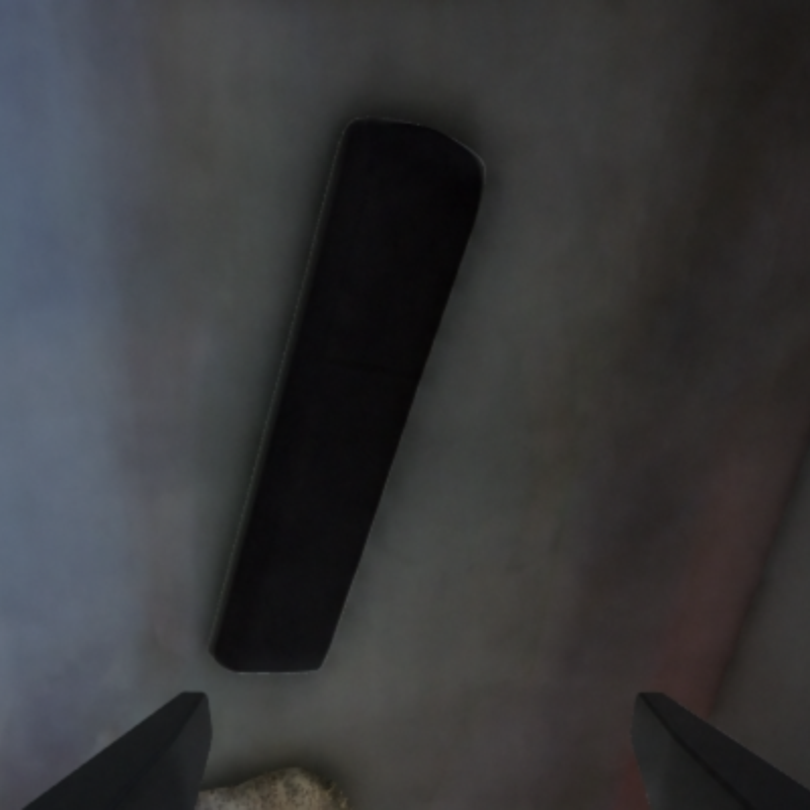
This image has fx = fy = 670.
Question: The black remote controller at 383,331 is the target. How far do I shift sideways and vertically to align in cm? Roughly is fine. Number only. Count right and down as positive.
Answer: -1, -3

Question: The point at 102,114 is the target. How far do I shift sideways and vertically to align in cm? Roughly is fine. Number only. Use signs: + is right and down.
Answer: -8, -10

Question: The point at 709,302 is the target. How far do I shift sideways and vertically to align in cm? Roughly is fine. Number only. Use signs: + is right and down.
Answer: 13, -3

Question: How far is the point at 270,594 from the end of the gripper fingers in cm? Roughly is fine. Number only.
Answer: 14

Question: How much reach is still needed along the approach axis to get level with the black remote controller in cm? Roughly is fine. Number only.
Answer: 12

